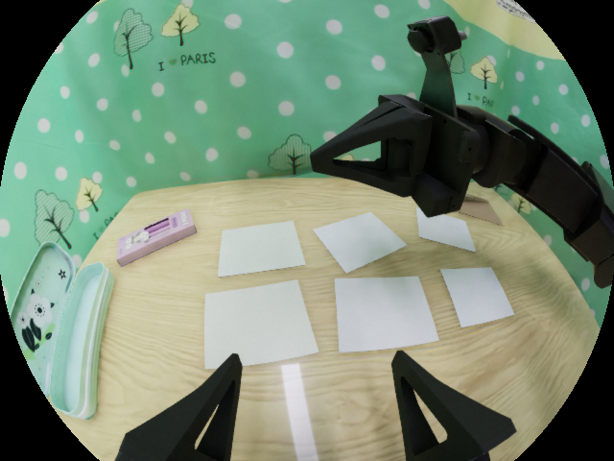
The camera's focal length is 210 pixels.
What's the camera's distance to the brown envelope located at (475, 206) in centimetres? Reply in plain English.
Around 37.5cm.
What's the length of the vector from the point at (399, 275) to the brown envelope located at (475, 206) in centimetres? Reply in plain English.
Close to 31.3cm.
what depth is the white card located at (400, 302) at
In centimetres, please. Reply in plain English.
I'd say 21.5cm.
